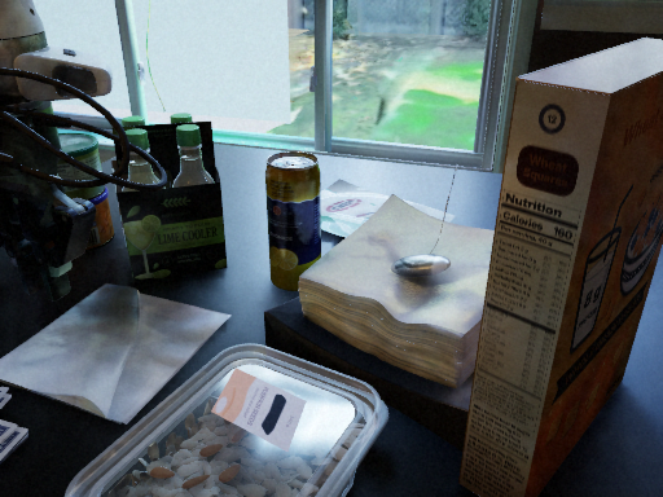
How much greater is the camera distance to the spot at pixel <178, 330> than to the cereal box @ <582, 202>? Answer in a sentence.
The spot at pixel <178, 330> is 29.4 centimeters farther back.

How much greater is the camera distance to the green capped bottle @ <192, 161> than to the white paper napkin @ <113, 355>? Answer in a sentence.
The green capped bottle @ <192, 161> is 10.2 centimeters farther back.

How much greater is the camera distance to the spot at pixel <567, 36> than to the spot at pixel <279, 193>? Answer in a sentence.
The spot at pixel <567, 36> is 76.1 centimeters farther back.

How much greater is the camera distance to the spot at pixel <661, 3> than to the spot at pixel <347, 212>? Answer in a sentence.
The spot at pixel <661, 3> is 45.4 centimeters farther back.

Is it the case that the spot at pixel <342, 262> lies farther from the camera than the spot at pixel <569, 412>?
yes

